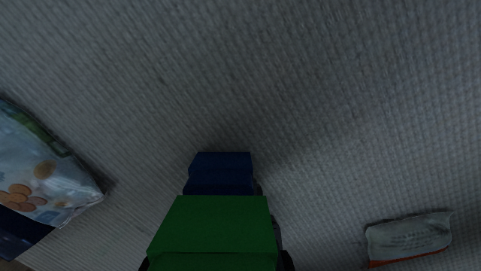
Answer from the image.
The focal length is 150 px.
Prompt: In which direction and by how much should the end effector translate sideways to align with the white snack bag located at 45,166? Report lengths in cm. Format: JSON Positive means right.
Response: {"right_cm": -19.1}

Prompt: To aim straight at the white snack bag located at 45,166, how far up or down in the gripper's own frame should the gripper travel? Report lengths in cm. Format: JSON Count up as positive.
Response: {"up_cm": 2.3}

